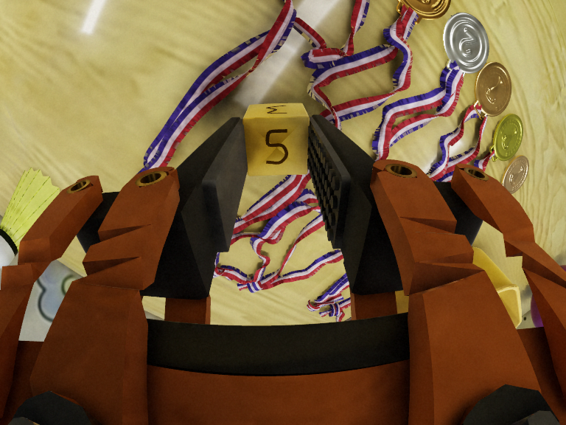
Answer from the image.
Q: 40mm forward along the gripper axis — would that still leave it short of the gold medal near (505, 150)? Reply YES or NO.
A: NO
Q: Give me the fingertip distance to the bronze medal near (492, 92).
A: Roughly 143mm.
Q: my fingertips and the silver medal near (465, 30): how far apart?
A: About 127mm from the silver medal near (465, 30).
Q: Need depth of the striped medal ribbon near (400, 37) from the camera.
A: The striped medal ribbon near (400, 37) sits about 90mm away.
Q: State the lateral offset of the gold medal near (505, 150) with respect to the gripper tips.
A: Approximately 168mm to the right.
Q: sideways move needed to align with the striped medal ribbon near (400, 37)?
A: Should be 60mm to the right.
